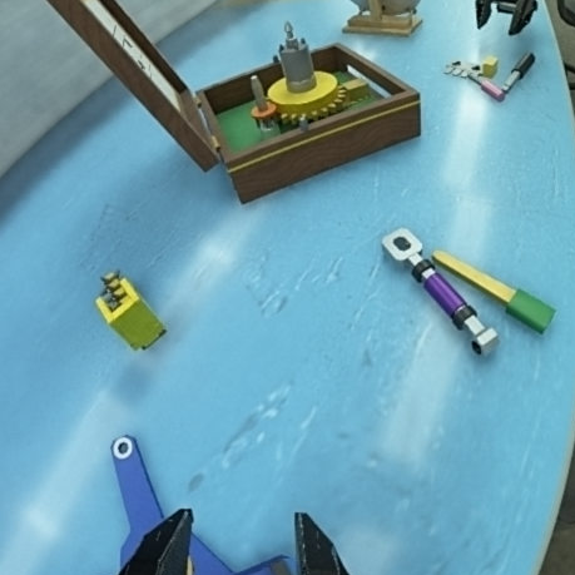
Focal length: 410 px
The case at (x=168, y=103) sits 225 millimetres from the camera.
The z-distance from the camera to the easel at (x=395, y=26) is 453 millimetres.
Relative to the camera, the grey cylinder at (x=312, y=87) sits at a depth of 314 millimetres.
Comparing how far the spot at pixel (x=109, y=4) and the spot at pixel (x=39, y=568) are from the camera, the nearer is the spot at pixel (x=39, y=568).
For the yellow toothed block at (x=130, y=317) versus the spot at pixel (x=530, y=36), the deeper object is the spot at pixel (x=530, y=36).
